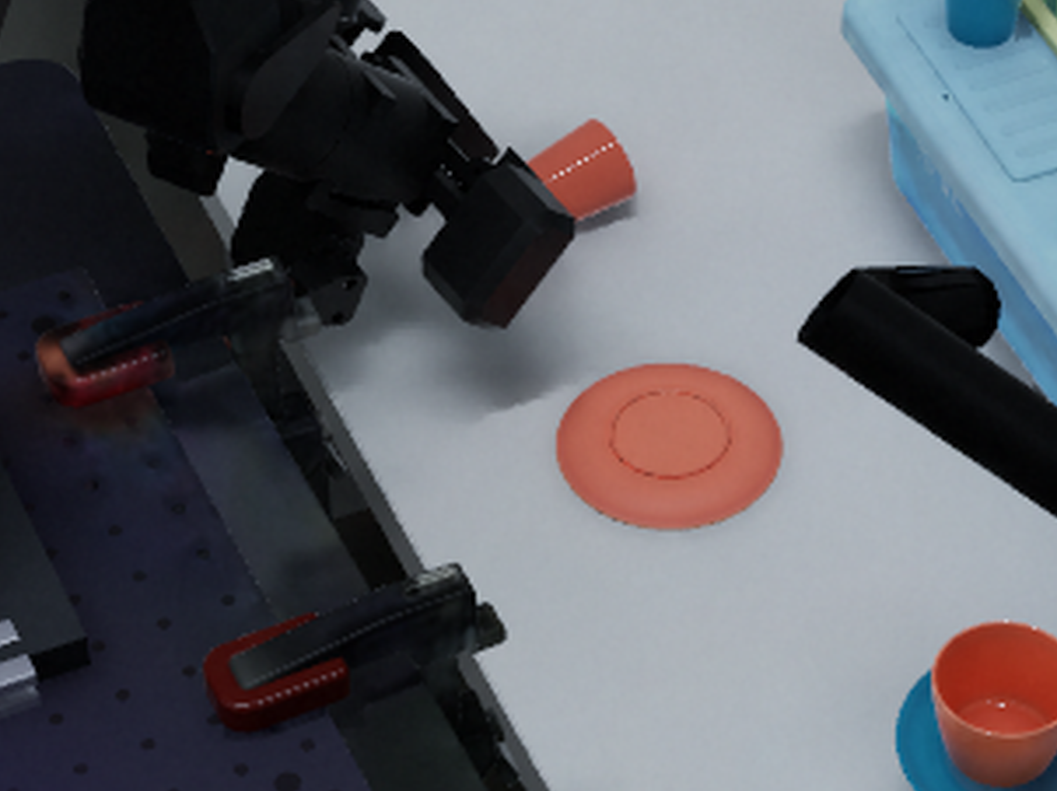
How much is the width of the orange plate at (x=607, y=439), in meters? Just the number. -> 0.1
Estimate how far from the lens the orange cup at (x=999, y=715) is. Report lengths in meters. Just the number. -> 1.6
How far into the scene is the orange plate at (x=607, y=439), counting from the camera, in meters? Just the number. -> 1.7
